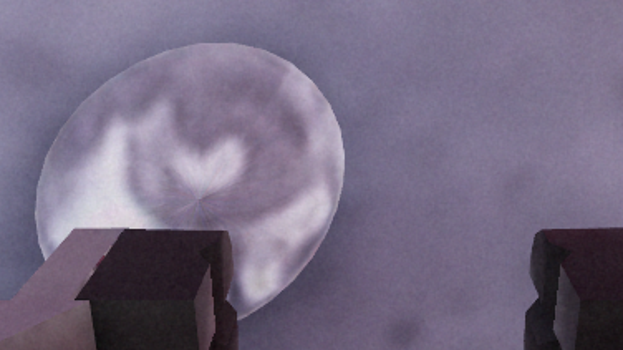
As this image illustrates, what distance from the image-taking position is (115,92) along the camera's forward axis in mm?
84

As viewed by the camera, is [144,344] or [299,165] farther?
[299,165]

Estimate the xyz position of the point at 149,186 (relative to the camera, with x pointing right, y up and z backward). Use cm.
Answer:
(-1.7, -0.1, -8.5)

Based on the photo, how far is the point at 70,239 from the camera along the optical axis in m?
0.072

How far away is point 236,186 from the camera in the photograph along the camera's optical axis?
0.286 feet

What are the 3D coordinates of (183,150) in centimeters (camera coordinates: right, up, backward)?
(-1.4, 0.3, -8.5)

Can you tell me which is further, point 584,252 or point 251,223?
point 251,223

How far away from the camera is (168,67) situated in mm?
84

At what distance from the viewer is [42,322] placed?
5.8cm

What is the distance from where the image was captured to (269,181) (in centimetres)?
8.8

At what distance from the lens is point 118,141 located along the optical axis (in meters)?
0.084

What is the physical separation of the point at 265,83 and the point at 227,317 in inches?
1.01

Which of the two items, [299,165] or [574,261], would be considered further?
[299,165]

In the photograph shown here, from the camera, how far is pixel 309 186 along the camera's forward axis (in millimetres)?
90

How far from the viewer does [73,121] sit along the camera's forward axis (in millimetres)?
84

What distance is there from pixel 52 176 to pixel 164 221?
0.041 ft

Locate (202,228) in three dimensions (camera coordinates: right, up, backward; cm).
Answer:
(-1.2, -0.6, -8.7)

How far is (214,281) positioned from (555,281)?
0.103 ft
